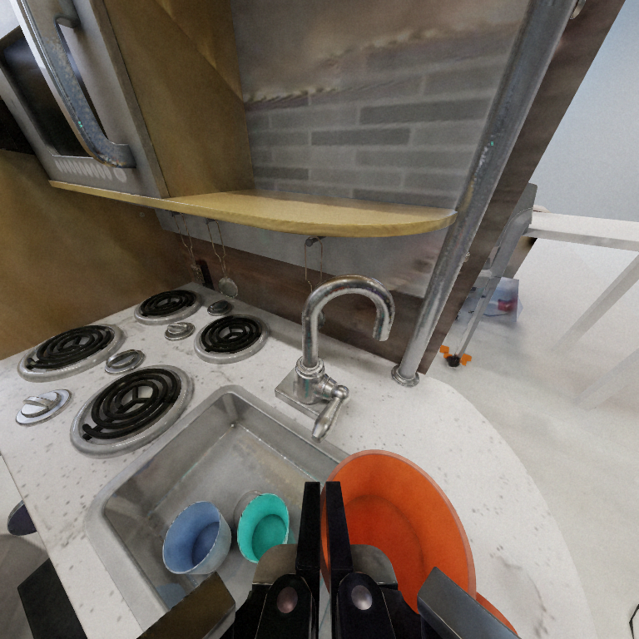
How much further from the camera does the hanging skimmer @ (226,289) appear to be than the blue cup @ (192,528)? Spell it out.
Nineteen centimetres
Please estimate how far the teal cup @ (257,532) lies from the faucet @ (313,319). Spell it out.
Twenty-five centimetres
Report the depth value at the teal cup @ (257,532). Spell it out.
Twenty-five centimetres
